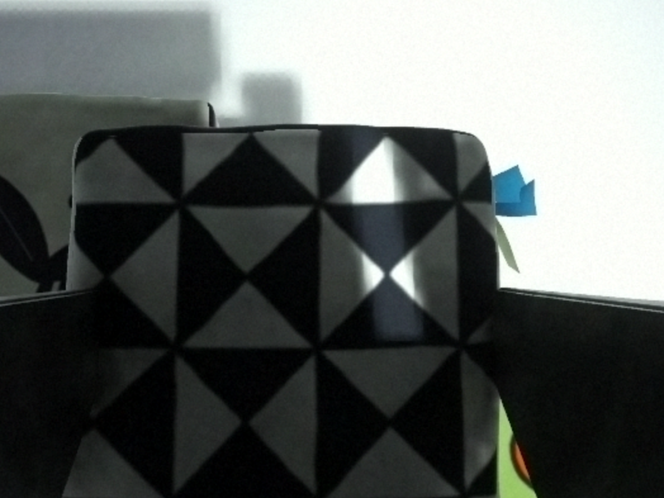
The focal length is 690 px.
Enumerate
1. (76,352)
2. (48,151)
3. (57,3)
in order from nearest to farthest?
(76,352), (48,151), (57,3)

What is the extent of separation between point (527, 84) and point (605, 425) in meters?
0.233

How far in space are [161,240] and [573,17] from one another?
24.2cm

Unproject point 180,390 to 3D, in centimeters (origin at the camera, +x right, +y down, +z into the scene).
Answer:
(-2.6, 2.4, 11.9)

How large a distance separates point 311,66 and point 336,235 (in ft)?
0.588

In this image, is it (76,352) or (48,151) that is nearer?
(76,352)

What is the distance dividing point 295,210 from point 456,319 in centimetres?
3.4

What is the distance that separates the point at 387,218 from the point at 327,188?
1.2 centimetres

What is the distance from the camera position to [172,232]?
12.1 cm

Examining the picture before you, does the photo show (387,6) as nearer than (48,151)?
No

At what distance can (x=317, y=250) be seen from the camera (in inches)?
4.81

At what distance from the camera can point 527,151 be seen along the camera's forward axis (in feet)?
0.962

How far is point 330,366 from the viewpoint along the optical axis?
0.121 m

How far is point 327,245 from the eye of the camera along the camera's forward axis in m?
0.122

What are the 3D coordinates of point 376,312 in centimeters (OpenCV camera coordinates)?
(0.8, 1.1, 12.2)

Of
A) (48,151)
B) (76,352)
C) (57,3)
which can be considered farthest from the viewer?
(57,3)

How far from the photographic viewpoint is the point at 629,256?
0.970ft

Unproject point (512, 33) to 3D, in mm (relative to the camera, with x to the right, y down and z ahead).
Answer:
(77, -92, 295)

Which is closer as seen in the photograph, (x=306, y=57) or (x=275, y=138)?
(x=275, y=138)

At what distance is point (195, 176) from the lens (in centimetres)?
12.1

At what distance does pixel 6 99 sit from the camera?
194 mm

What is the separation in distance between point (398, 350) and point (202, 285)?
0.036 m

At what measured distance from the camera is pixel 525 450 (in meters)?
0.111
